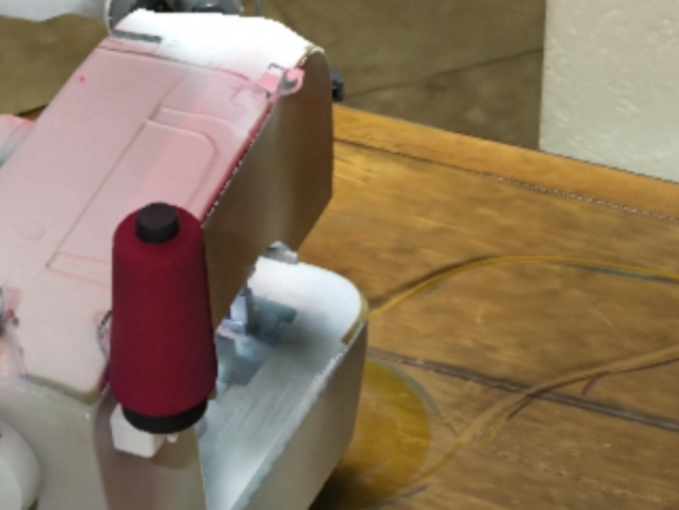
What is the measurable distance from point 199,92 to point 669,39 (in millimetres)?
1214

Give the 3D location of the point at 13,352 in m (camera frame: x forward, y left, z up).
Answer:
(1.881, 0.157, -0.047)

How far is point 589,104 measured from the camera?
3.263m

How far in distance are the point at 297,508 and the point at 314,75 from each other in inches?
9.94

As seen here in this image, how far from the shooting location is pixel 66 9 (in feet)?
7.735

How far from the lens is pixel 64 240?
1.944 m

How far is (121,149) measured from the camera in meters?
1.997

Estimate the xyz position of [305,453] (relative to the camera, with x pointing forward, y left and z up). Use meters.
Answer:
(2.157, 0.019, -0.110)

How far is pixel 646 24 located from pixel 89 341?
1.377 m

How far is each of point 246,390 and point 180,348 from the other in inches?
12.48

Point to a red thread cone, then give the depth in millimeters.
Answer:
(168,242), 1810 millimeters

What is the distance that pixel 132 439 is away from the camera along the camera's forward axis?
188.3 cm

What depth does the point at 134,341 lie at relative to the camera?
1.832 m

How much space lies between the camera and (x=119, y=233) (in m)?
1.818

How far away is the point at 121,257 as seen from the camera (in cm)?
181.0
